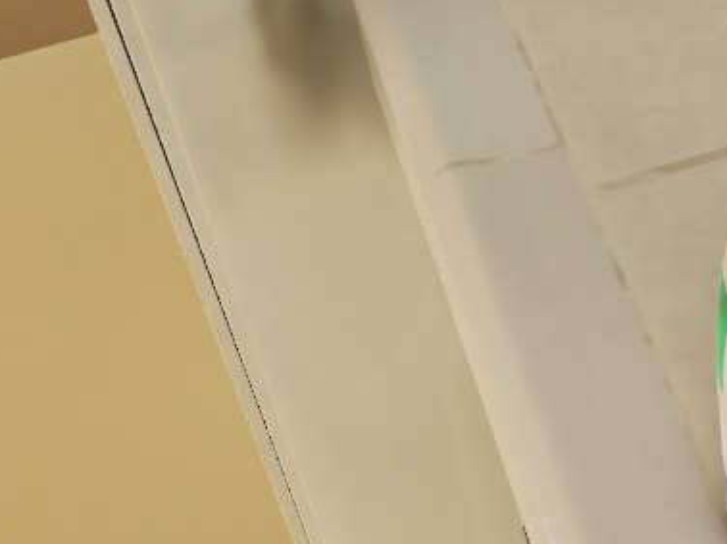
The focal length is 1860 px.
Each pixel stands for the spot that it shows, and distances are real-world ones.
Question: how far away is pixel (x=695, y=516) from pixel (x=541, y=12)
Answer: 194 mm

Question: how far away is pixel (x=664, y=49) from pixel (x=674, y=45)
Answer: 3 mm

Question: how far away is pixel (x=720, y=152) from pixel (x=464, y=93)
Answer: 82 mm

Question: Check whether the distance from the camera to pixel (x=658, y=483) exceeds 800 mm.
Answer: no

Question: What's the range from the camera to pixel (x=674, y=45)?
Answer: 564 mm

